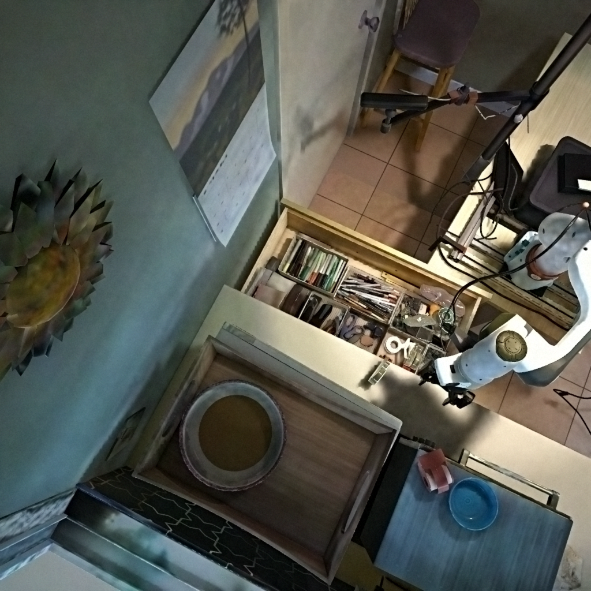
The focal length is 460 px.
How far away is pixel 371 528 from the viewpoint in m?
1.255

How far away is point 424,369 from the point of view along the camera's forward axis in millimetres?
1192

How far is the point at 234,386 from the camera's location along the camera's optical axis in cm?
111.9

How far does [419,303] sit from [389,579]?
894 millimetres

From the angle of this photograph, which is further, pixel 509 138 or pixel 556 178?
pixel 509 138

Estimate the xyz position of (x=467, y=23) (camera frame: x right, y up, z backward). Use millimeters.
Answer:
(786, 1246, -2091)

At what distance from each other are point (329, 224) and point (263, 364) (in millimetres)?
661

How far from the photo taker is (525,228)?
1685mm

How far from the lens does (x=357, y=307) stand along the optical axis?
1.668 meters

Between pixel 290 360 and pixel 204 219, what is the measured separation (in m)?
0.408

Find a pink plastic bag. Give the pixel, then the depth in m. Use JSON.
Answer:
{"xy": [431, 292], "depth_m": 1.632}

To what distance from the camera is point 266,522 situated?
1.069 metres

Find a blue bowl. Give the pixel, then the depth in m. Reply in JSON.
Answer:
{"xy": [475, 503], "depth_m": 1.135}

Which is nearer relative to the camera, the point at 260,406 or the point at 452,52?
the point at 260,406

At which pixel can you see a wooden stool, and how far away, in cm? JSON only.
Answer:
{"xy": [431, 31], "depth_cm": 207.9}

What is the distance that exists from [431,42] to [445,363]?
5.432ft

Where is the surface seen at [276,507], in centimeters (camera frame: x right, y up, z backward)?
(-4.4, -50.0, -107.7)

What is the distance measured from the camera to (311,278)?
5.583 ft

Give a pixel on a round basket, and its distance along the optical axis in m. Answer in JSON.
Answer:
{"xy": [239, 423], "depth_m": 1.110}

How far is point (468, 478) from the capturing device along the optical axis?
3.650 ft

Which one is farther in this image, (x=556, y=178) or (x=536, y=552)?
(x=556, y=178)
